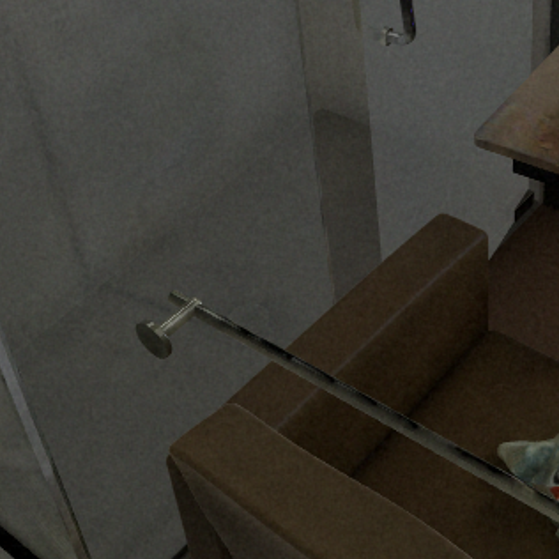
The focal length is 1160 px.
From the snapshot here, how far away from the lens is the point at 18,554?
245.8 centimetres

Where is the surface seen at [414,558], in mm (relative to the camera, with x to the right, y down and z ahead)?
(154, 319, 1360)

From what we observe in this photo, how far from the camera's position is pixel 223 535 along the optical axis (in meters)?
1.671

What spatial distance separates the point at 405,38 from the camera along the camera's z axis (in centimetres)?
198.4

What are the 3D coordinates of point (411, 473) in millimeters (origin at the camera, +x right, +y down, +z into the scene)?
(216, 318, 1942)

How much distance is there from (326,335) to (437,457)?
299mm

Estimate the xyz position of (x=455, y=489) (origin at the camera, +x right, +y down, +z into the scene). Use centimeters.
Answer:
(28.2, 33.6, 190.5)

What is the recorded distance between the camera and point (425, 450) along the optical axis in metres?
1.969

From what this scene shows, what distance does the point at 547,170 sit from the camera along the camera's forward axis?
80.64 inches

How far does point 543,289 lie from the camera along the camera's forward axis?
284.3 cm

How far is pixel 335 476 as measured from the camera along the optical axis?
1.453 meters

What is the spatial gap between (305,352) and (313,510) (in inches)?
16.99

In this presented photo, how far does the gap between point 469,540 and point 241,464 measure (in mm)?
525

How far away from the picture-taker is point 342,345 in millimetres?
1822

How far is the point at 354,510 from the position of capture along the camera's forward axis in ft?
4.639
